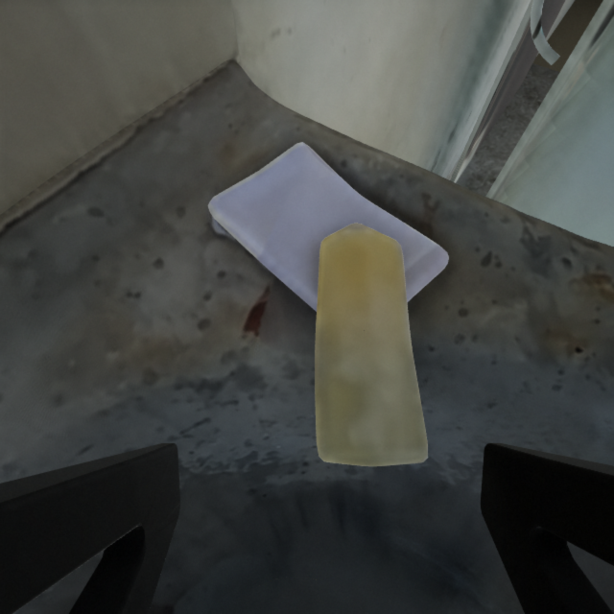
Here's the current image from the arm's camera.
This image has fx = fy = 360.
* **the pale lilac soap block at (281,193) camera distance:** 17.2 cm
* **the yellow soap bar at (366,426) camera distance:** 11.9 cm
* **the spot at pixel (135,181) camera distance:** 17.9 cm
